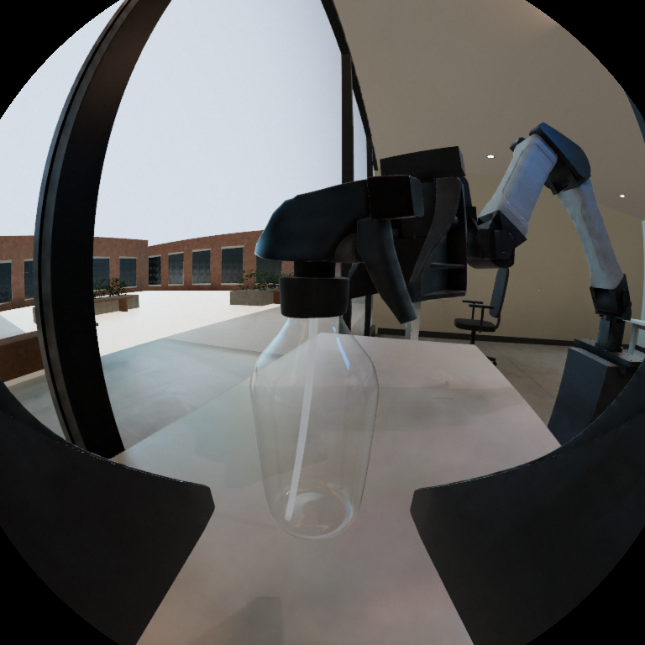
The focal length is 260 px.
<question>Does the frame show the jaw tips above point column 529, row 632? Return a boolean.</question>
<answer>True</answer>
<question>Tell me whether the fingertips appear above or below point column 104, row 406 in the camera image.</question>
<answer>Below</answer>
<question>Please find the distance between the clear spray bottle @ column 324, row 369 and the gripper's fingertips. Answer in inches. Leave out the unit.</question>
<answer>2.1</answer>
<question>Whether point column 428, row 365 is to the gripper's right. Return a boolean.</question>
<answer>True</answer>
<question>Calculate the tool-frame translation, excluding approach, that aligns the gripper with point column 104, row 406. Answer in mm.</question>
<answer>left: 214 and down: 29</answer>
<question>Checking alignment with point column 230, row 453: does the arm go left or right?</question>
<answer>left</answer>
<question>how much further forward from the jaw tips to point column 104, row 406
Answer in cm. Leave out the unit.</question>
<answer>11.1</answer>
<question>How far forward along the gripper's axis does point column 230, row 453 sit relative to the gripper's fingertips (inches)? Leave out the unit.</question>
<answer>4.7</answer>
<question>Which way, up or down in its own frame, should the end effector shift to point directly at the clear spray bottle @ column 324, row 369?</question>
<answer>up</answer>
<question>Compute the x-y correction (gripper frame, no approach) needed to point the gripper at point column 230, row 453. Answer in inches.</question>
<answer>left: 3.0 and down: 2.4</answer>
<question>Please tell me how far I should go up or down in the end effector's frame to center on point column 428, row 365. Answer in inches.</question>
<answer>down: 1.7</answer>
